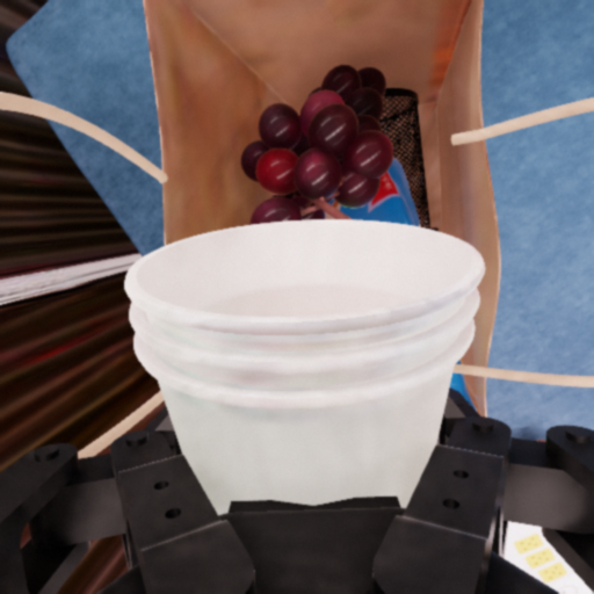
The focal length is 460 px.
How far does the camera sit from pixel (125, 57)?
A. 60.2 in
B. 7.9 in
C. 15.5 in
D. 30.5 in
C.

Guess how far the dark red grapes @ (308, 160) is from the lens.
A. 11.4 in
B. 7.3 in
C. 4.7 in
B.

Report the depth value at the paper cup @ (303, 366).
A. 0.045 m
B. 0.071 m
B.

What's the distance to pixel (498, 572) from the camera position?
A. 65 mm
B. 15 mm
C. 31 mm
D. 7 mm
A.

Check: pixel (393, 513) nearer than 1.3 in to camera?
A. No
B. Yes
A.

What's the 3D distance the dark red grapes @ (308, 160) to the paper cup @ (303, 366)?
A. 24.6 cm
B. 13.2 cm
B.

